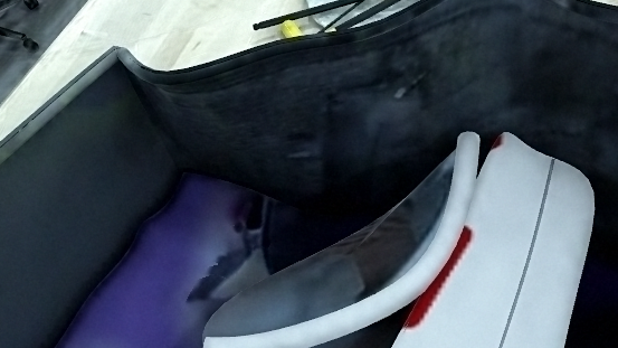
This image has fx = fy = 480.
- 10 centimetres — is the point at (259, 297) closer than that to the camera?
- nope
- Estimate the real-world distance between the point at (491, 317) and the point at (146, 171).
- 19.7 centimetres
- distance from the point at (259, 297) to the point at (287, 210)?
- 10.1 centimetres
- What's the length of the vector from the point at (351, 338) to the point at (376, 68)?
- 12.9 centimetres
